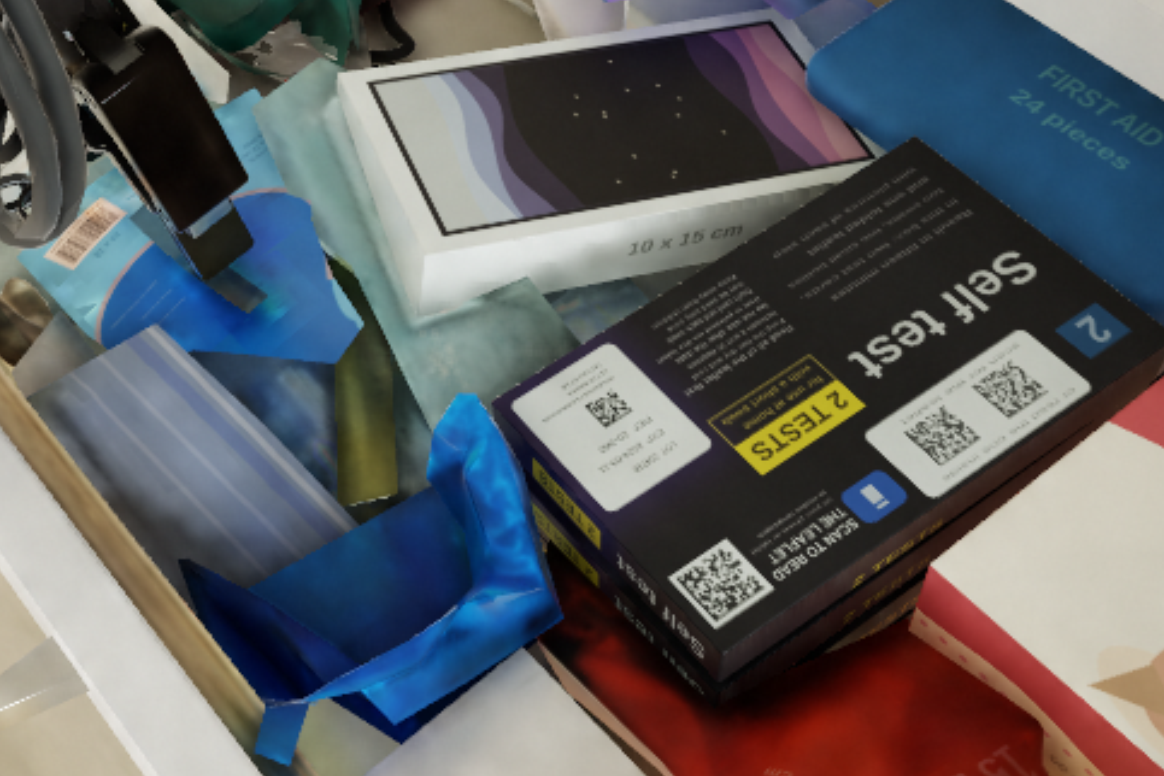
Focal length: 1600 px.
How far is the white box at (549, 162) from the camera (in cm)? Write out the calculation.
True span: about 16.9 cm
Endpoints: (373, 196), (828, 109)
Apparent span = sqrt((828 - 373)^2 + (196 - 109)^2) = 463 px
Depth = focal length * true span / apparent span = 1600 * 16.9 / 463 = 58.4 cm
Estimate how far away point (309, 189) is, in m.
0.56
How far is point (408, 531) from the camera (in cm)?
50.9
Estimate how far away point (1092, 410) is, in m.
0.48
